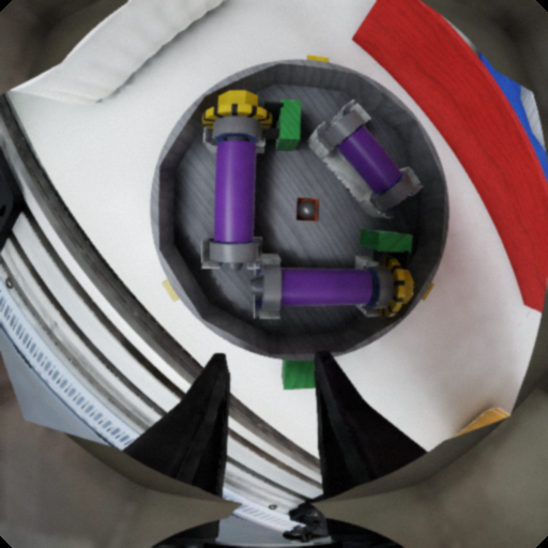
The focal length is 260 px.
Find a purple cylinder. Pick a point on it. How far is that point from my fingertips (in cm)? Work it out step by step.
Where the fingertips would meet: pixel (271, 363), depth: about 10.4 cm
Purple cylinder: pixel (232, 224), depth: about 10.7 cm
Ahead = object depth - fingertip depth = 10.7 - 10.4 = 0.3 cm
Right of the fingertips: about -1.6 cm
Down from the fingertips: about -5.8 cm
Straight-line distance = sqrt(ahead^2 + right^2 + down^2) = sqrt(0.3^2 + (-1.6)^2 + (-5.8)^2) = 6.0 cm
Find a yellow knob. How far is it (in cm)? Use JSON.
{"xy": [231, 102], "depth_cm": 9.5}
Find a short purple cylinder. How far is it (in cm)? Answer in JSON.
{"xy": [375, 171], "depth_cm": 10.7}
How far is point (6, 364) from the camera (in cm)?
15.6
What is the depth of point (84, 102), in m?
0.11
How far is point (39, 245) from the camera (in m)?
0.14
